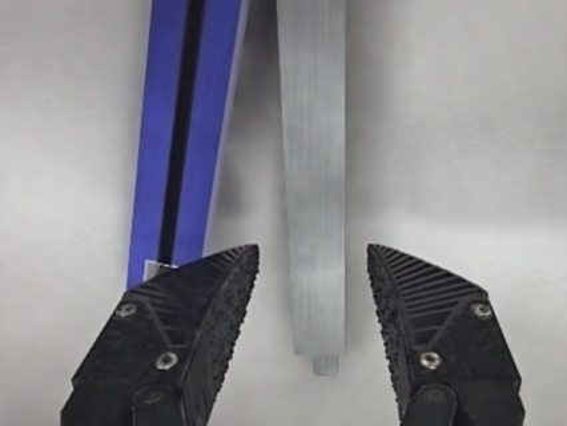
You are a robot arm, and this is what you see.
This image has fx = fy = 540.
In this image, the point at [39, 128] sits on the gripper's left.
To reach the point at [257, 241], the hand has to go left.
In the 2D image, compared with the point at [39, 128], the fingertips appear lower.
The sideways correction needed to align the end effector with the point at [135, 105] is 6.3cm to the left.
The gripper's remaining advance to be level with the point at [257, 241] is 1.6cm.
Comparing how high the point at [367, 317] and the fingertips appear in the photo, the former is lower.
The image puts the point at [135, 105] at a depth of 18.9cm.
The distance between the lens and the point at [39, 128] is 19.3cm.
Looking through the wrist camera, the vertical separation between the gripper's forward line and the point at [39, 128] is 4.2cm up.
